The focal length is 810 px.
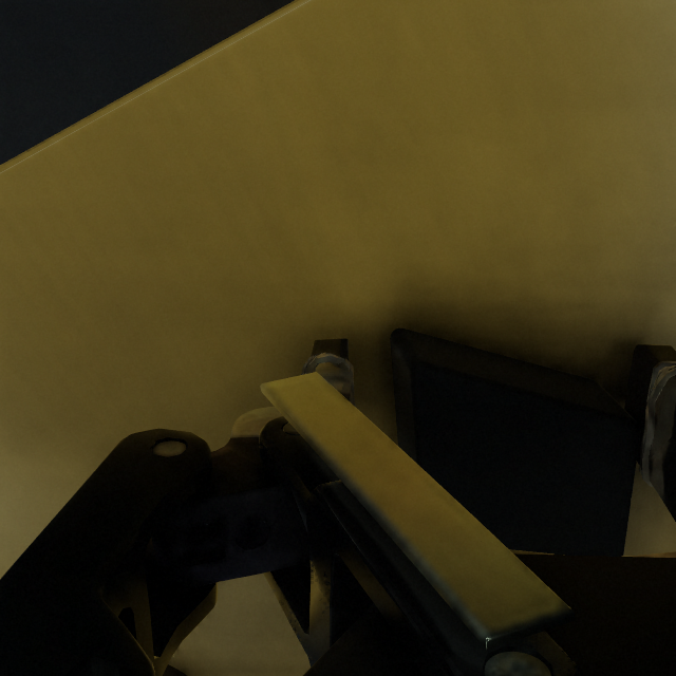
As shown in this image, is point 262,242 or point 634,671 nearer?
point 634,671

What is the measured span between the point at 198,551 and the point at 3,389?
0.255 feet

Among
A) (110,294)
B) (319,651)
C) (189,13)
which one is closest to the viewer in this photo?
(319,651)

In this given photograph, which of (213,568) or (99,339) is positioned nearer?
(213,568)

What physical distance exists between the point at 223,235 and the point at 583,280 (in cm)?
7.3

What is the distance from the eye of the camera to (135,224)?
0.16m

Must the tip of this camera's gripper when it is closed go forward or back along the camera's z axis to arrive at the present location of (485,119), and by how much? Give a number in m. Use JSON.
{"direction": "back", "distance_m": 0.019}

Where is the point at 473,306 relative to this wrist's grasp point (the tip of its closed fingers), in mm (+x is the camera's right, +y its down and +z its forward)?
(-3, -15, -6)

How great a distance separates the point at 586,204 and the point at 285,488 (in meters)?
0.09

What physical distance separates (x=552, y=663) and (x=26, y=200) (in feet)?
0.43

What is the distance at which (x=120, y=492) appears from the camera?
104mm

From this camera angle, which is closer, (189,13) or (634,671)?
(634,671)

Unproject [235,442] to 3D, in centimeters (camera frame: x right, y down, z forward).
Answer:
(-1.6, 1.6, 12.8)

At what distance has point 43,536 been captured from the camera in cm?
9.6

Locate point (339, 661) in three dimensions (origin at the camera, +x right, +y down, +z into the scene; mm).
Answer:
(0, 32, 81)

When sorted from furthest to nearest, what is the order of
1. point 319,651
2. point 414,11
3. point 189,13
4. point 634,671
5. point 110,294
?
point 189,13 → point 110,294 → point 414,11 → point 319,651 → point 634,671

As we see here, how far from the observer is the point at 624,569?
0.311 ft

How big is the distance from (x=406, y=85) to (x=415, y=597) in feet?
0.33

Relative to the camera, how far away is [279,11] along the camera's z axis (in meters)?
0.15

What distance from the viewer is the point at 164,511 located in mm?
105

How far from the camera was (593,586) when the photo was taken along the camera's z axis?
92 millimetres

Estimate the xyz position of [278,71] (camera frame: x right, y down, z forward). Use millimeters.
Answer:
(-11, -49, 150)

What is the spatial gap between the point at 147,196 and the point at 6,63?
0.832ft

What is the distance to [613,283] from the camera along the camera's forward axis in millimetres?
164

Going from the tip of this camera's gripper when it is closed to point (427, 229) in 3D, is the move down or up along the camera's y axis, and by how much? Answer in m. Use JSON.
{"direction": "up", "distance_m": 0.030}

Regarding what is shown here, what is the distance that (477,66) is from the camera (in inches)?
5.85

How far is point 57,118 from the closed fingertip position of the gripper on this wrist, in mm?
283
